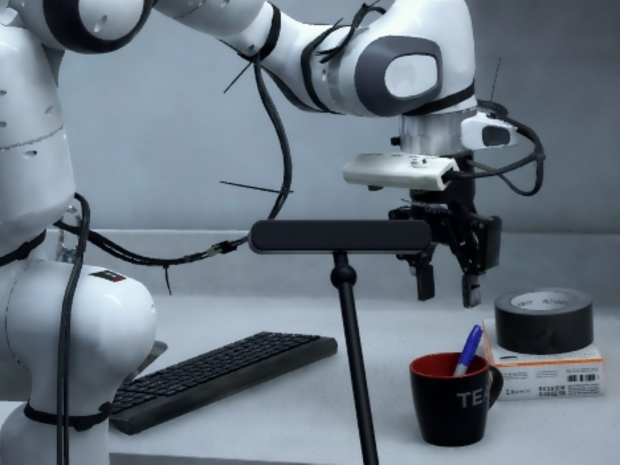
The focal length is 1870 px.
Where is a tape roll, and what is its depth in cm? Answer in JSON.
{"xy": [529, 309], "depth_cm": 231.1}
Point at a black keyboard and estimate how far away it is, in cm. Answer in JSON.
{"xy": [137, 406], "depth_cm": 225.5}
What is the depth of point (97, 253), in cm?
281.2
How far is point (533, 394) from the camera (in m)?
2.20
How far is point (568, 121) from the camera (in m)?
2.51
